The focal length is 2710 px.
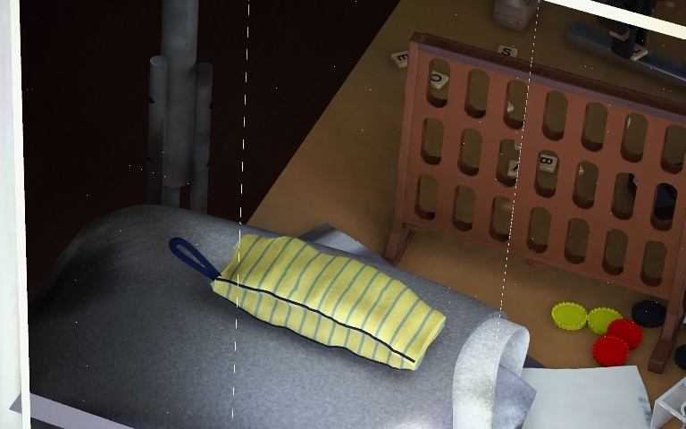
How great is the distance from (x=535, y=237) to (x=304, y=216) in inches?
8.32

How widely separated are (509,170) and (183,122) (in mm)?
603

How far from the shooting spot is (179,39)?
294.5cm

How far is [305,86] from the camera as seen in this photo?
3.82m

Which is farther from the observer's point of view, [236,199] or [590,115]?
[236,199]

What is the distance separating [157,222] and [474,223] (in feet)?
0.91

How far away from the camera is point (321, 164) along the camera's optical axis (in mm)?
2521

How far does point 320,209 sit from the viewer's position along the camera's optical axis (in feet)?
8.11

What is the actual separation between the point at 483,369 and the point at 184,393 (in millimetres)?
246

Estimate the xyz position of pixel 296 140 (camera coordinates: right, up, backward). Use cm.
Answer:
(-6.5, 10.1, -372.6)

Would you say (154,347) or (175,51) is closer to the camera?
(154,347)

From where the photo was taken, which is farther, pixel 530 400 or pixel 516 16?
pixel 516 16

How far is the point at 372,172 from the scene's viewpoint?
251.8 cm

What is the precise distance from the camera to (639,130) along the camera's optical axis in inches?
101.96

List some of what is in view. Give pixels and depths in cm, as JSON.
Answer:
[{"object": "black disc", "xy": [650, 317], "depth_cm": 238.1}, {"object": "red disc", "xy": [610, 356], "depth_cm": 233.7}, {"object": "pencil case", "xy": [357, 295], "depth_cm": 217.6}, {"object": "lime-green disc", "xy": [575, 319], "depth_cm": 237.3}, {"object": "coat stand", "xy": [189, 98], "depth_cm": 300.6}]

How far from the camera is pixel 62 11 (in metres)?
3.92

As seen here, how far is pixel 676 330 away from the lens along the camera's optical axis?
2.35 metres

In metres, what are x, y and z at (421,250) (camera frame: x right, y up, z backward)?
(0.070, -0.033, -2.437)
